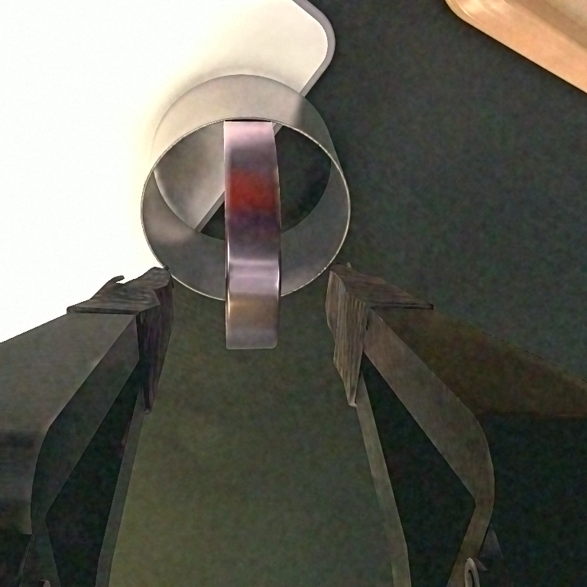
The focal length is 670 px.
> Give the 3D distance separating the spot at pixel 416,519 and the metal ring at 258,261. I need it in cm. Answer in a sentence.
It's about 5.9 cm.
> distance from camera to the spot at pixel 585,108 (cm)? Tell me briefly.
Maybe 20.1 cm.
> Looking at this photo, what's the depth of the spot at pixel 571,244 (cm)? Answer in a sentence.
That's 22.7 cm.
> Could you figure out which of the metal ring at 258,261 and the spot at pixel 79,407 is farther away? Answer in a sentence.
The metal ring at 258,261 is further.
> Can you tell if the spot at pixel 486,169 is more than 40 cm away from the camera? Return a boolean.
false
